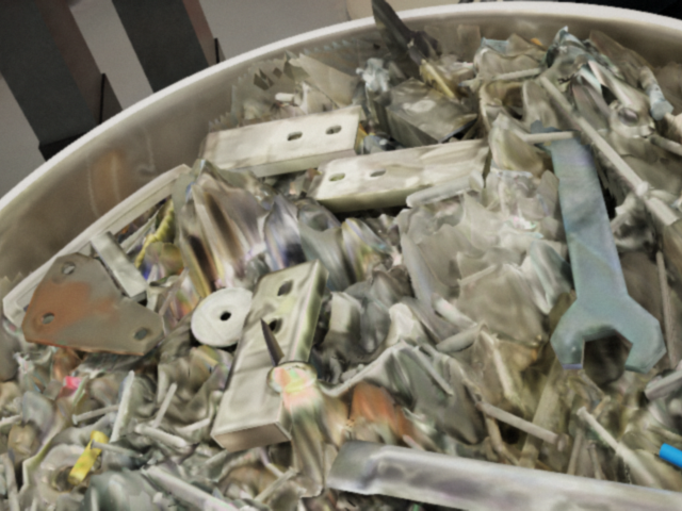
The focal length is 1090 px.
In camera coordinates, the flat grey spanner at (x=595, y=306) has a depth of 25.8 centimetres.
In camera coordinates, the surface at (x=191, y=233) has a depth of 30.6 centimetres.
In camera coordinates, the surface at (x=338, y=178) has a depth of 33.1 centimetres.
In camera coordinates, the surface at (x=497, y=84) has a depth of 31.8 centimetres.
